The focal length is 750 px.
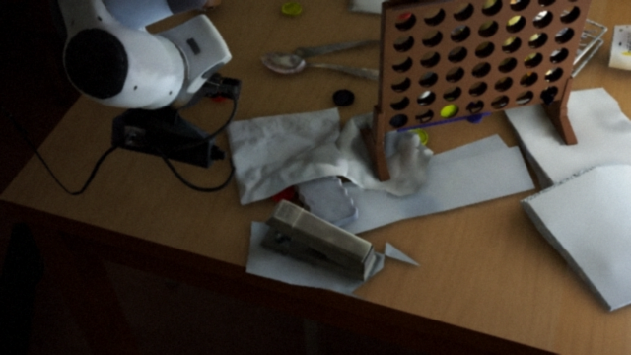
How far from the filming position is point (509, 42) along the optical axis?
107.4cm

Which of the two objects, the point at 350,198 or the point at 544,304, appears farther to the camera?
the point at 350,198

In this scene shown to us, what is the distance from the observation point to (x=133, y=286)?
70.11 inches

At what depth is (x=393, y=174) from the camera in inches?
39.22

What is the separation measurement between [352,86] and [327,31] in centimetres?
13.8

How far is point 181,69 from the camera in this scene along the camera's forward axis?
0.870 metres

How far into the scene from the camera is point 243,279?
934 mm

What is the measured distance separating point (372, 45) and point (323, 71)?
3.81 inches

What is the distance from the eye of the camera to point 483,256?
2.994 ft

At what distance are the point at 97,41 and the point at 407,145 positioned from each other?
1.429 feet

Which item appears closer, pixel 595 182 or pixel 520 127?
pixel 595 182

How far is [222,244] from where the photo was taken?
36.81 inches

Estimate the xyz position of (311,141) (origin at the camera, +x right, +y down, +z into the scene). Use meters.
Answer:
(-0.006, -0.050, 1.046)

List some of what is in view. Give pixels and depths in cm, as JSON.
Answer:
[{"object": "crumpled white paper", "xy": [415, 154], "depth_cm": 99.8}, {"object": "dark disc", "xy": [340, 96], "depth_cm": 110.1}, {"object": "stapler", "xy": [321, 248], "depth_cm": 88.2}, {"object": "brown game rack", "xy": [565, 63], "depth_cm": 96.7}]

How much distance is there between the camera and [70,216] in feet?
3.183

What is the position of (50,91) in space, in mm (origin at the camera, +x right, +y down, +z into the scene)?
(-791, -258, 2247)

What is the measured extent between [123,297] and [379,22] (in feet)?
3.075

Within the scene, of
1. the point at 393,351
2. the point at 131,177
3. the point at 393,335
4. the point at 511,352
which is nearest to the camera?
the point at 511,352
